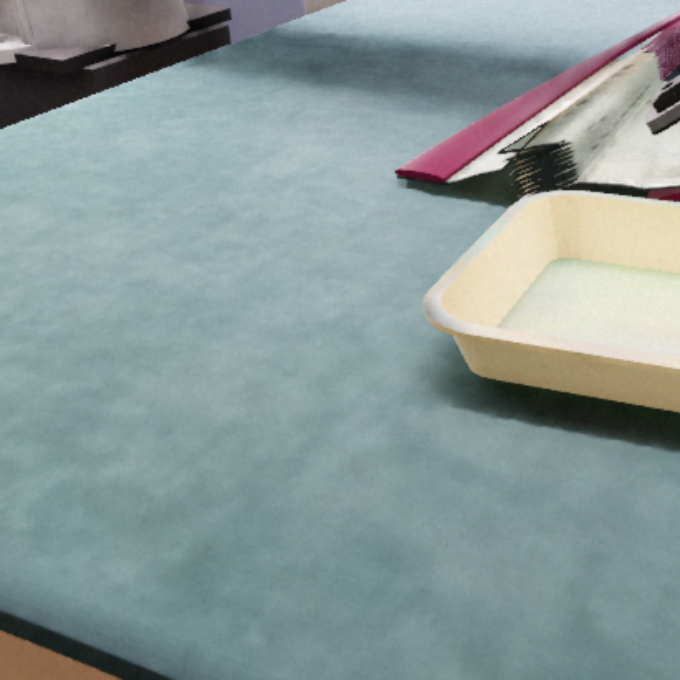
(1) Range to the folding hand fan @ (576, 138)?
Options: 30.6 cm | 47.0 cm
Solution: 47.0 cm
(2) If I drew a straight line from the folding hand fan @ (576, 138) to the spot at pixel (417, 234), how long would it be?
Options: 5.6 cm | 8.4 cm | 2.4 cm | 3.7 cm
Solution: 8.4 cm
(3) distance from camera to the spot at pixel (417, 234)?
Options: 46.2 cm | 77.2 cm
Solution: 46.2 cm
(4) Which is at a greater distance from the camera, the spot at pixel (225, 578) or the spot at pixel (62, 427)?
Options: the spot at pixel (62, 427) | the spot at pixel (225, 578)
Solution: the spot at pixel (62, 427)
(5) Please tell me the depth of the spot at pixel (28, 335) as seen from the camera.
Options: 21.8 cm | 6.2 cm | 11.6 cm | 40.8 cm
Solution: 40.8 cm
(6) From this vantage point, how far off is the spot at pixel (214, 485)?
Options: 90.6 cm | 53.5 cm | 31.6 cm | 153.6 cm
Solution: 31.6 cm
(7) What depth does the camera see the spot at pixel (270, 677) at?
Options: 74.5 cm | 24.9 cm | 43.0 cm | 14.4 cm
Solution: 24.9 cm
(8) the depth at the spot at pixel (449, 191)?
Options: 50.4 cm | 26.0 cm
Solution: 50.4 cm
